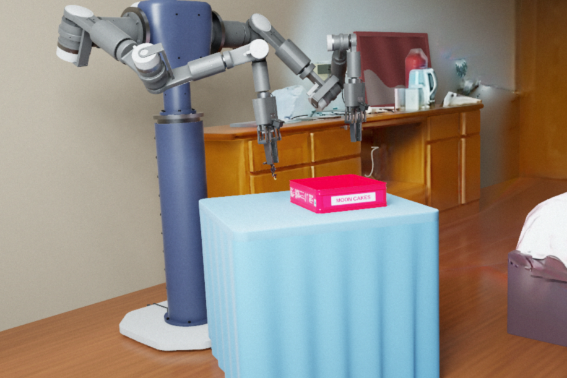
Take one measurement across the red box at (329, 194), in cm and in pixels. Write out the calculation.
Actual size ≈ 31.5 cm
Edge pixels: (290, 198), (386, 189)
Size in the image = √((386 − 290)² + (198 − 189)²) = 96 px
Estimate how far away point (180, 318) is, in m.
2.56
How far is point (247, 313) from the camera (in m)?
1.86
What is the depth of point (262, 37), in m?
2.69
